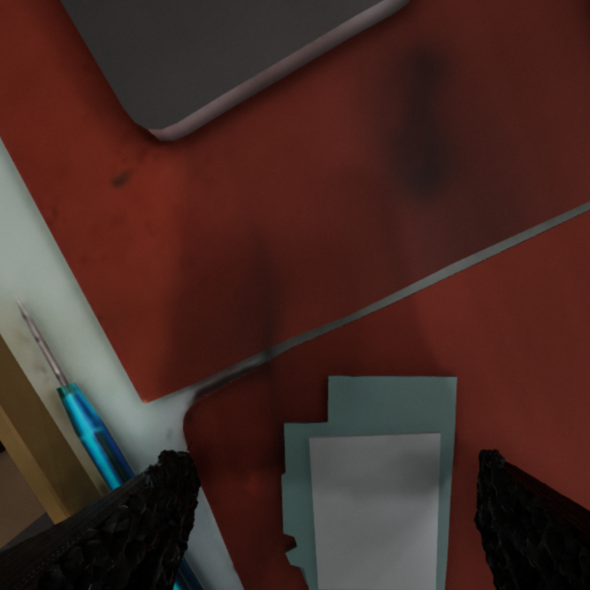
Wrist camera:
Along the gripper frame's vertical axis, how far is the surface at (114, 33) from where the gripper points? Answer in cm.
up 9.6 cm
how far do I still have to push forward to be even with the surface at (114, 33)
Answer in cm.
3.1 cm
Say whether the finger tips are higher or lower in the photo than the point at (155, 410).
lower
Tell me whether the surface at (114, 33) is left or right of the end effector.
left
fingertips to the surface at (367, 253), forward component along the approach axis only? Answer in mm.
25 mm
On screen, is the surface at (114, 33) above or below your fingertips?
above
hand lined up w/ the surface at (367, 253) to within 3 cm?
nope
